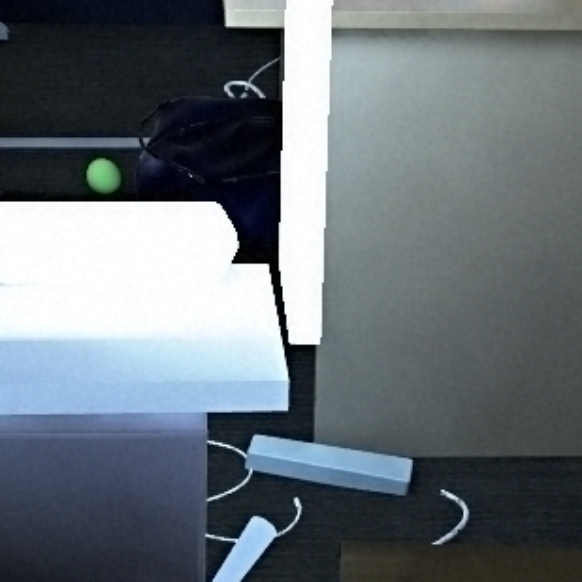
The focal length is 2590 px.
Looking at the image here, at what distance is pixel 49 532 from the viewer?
9.171 feet

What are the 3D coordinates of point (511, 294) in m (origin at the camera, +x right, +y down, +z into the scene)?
(0.321, 0.006, 3.768)

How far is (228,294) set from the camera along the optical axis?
8.508 ft

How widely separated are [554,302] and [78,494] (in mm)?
1188

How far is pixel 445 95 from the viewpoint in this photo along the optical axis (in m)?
3.63

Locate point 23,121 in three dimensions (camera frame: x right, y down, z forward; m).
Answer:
(-0.528, -0.335, 5.106)

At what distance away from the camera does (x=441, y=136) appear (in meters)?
3.66

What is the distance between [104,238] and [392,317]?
123.6cm

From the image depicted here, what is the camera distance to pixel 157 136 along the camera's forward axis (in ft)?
15.35

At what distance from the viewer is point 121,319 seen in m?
2.54

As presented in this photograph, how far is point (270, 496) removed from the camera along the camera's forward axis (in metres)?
3.76

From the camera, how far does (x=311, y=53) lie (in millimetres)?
2421

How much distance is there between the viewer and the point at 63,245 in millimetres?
2585

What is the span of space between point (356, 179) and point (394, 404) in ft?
1.20

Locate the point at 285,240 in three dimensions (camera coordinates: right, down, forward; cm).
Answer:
(-0.6, -5.1, 260.8)
